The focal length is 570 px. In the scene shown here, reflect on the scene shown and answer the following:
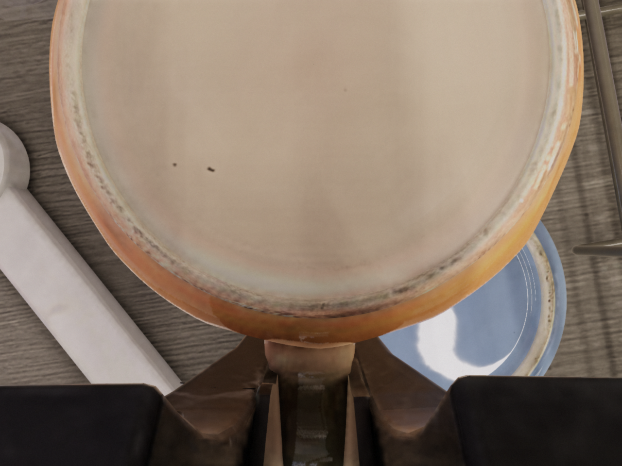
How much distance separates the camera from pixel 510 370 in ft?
0.70

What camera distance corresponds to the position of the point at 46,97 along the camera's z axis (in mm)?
309

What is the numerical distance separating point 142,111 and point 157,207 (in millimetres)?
14

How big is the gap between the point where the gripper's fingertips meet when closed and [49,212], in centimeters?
22.0

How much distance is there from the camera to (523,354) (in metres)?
0.21

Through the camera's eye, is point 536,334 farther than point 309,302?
Yes

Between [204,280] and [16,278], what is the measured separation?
0.24 m

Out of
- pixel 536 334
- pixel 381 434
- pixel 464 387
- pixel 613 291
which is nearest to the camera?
pixel 464 387

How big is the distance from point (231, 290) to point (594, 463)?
5.5cm

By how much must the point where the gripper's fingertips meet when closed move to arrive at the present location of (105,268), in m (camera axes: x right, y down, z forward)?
(-0.111, 0.002, 0.164)

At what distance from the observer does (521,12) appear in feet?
0.26

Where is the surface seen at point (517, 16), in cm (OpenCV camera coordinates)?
(2.9, -3.1, 8.0)

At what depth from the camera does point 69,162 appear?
8.3 centimetres

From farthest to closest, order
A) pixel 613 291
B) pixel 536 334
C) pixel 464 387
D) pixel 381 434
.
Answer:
pixel 613 291 → pixel 536 334 → pixel 381 434 → pixel 464 387

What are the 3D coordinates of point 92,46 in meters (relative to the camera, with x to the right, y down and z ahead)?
(-0.031, -0.027, 0.081)

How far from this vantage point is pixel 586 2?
0.676ft

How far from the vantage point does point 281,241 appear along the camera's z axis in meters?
0.08

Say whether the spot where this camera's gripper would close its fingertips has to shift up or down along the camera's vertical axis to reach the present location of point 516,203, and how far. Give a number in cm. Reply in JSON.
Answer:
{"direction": "up", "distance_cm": 2.2}

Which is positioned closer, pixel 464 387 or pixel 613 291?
pixel 464 387

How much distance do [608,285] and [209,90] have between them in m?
0.28

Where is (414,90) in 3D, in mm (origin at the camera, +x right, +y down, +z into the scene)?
(15, -20, 81)

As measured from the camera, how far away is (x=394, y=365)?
0.328ft

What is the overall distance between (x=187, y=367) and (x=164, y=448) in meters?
0.28

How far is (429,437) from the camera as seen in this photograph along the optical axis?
4.3 centimetres

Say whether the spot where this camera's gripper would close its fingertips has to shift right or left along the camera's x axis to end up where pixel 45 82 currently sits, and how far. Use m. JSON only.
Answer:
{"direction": "left", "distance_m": 0.145}

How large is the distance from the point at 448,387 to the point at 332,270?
15.4 cm
